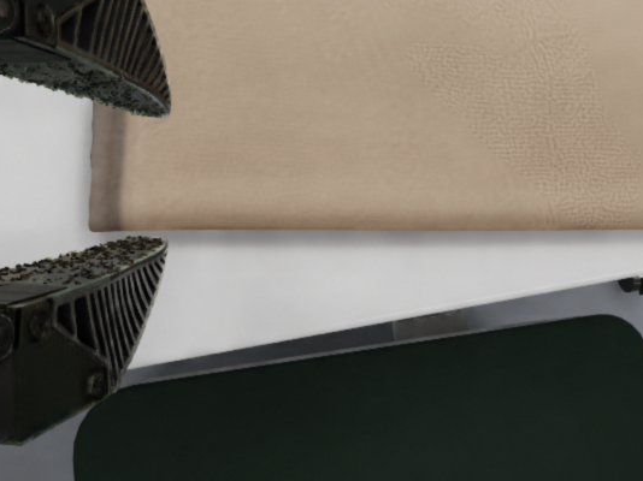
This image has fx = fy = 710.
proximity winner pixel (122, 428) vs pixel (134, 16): pixel (134, 16)
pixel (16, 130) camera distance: 24.1 centimeters
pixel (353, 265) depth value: 25.6 centimeters
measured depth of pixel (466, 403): 73.1 centimeters
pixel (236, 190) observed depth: 24.5 centimeters
